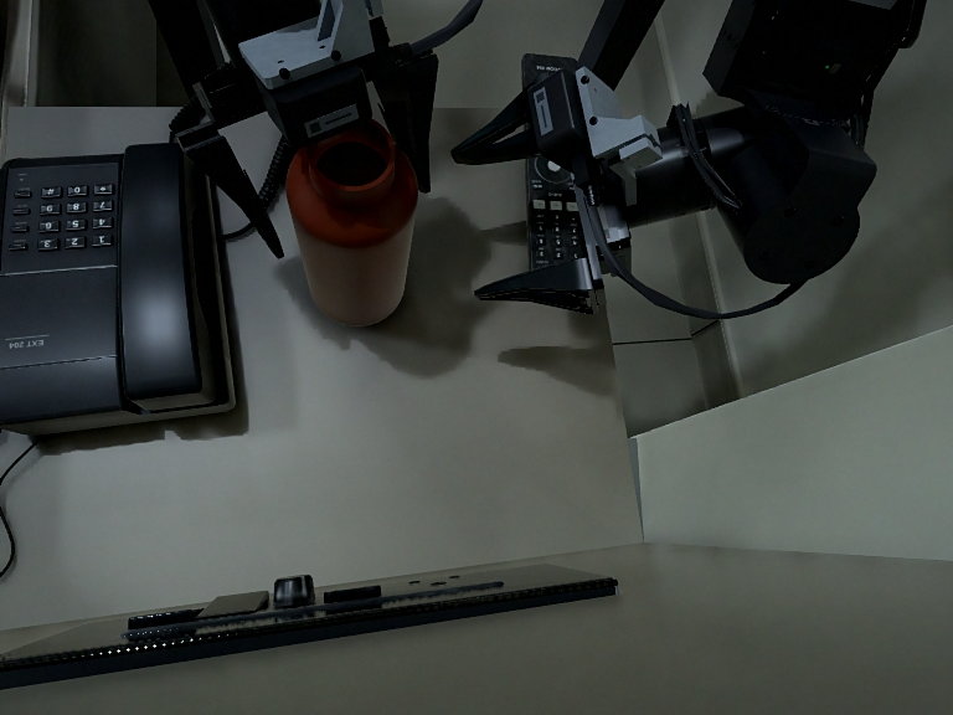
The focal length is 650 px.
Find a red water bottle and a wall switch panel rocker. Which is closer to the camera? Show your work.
Red water bottle: at (364, 260), depth ~ 37.5 cm
Wall switch panel rocker: at (235, 608), depth ~ 26.3 cm
Comparison: 26.3 < 37.5
Answer: wall switch panel rocker
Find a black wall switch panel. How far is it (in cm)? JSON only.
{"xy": [376, 612], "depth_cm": 23.6}
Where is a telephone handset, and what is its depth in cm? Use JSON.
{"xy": [156, 363], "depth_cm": 40.5}
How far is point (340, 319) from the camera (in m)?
0.49
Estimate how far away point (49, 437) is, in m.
0.45
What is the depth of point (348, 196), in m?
0.33
